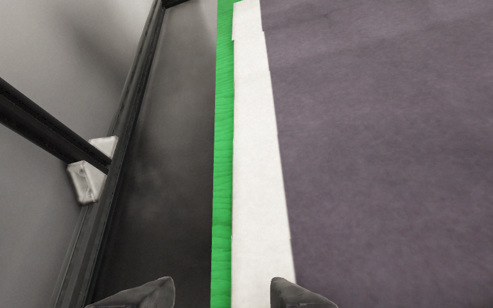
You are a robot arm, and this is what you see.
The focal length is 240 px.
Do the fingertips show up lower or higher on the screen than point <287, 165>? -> lower
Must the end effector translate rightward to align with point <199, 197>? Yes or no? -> no
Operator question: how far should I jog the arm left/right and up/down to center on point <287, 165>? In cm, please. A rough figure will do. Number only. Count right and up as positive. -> +3, +4
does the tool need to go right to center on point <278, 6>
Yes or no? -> yes
